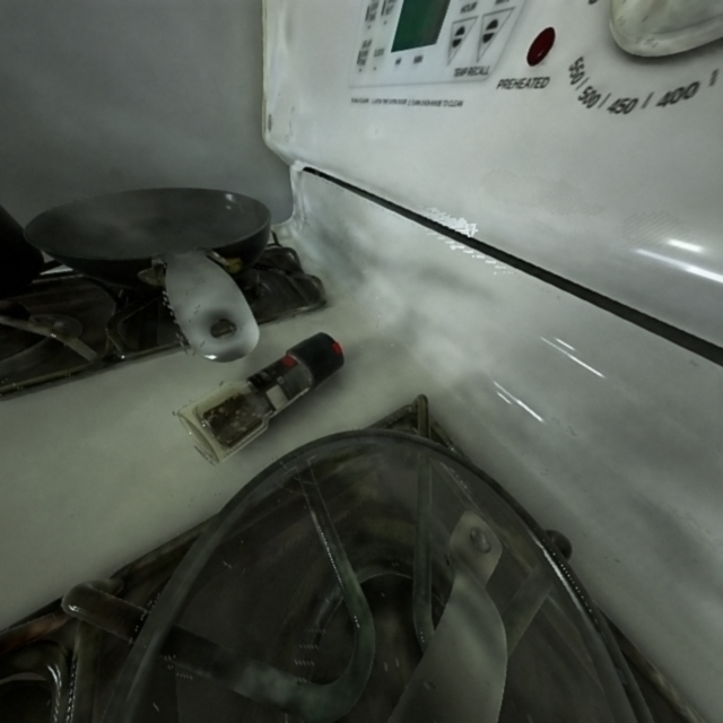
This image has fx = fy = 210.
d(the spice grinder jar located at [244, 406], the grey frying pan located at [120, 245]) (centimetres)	29
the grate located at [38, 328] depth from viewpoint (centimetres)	17
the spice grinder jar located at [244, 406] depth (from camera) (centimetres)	14
